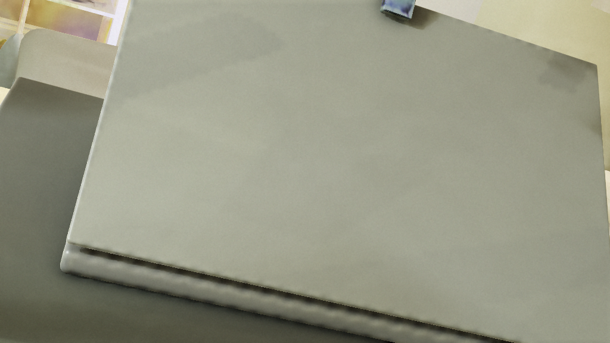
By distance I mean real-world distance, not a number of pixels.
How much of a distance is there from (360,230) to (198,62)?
140 mm

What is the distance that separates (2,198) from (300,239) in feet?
0.59

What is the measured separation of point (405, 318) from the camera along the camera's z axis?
1.508 ft

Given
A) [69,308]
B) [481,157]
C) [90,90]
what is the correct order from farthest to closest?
1. [90,90]
2. [481,157]
3. [69,308]

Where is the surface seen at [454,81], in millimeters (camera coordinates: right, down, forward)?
(102, -62, 543)

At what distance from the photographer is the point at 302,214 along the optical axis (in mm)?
461

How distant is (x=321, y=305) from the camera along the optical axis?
1.482 feet

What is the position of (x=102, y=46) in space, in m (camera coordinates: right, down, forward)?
(-0.572, -0.352, 2.242)

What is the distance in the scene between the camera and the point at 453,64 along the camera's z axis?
549mm

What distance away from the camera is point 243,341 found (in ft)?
1.38

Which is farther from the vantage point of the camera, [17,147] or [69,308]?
[17,147]

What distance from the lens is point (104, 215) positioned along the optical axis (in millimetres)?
422

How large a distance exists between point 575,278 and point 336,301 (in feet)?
0.55

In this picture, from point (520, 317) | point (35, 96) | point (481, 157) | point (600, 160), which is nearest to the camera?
point (520, 317)

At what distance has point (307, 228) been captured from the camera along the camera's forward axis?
459 millimetres

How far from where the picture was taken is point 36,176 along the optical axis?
510 mm

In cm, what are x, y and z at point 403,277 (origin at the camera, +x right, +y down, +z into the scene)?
(5.8, 6.2, 46.7)

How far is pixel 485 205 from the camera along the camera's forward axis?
1.668 ft

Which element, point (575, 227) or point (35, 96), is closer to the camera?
point (575, 227)

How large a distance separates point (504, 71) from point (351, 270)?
0.661ft

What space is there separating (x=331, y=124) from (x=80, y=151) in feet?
0.63

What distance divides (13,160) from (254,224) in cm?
18.1

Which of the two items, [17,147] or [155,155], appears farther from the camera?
[17,147]
